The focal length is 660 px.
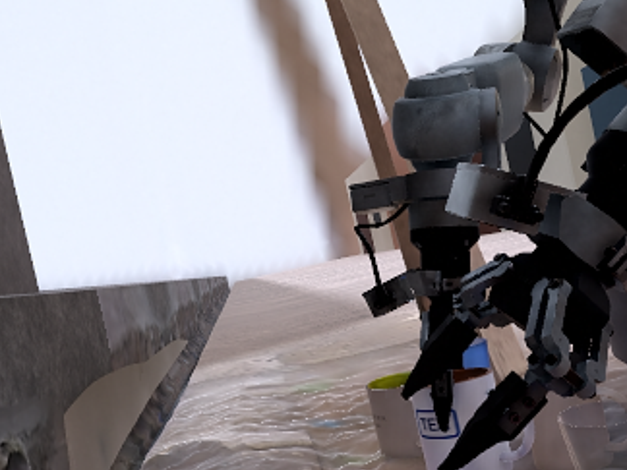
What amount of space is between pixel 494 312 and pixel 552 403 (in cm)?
32.0

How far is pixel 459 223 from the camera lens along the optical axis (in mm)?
629

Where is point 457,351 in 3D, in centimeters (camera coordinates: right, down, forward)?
(9.3, 7.4, 41.5)

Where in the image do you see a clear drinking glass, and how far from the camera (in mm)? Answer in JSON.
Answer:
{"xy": [589, 436], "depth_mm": 602}

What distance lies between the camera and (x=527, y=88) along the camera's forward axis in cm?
84.0

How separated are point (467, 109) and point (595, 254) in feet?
1.042

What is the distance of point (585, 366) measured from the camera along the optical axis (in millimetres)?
302

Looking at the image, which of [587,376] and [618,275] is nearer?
[587,376]

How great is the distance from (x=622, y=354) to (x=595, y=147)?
0.497 m

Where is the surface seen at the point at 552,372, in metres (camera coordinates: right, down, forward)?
(0.109, 0.062, 0.292)

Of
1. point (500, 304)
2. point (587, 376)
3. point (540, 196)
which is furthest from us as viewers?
point (500, 304)

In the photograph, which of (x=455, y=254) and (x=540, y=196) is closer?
(x=540, y=196)

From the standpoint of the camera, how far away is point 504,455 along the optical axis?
24.00 inches

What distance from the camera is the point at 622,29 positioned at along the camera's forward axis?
12.86 inches

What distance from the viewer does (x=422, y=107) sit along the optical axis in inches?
24.63

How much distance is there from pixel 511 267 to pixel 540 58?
0.621 m

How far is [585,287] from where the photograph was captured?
0.325 meters

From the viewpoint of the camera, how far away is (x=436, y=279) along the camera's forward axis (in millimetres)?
625
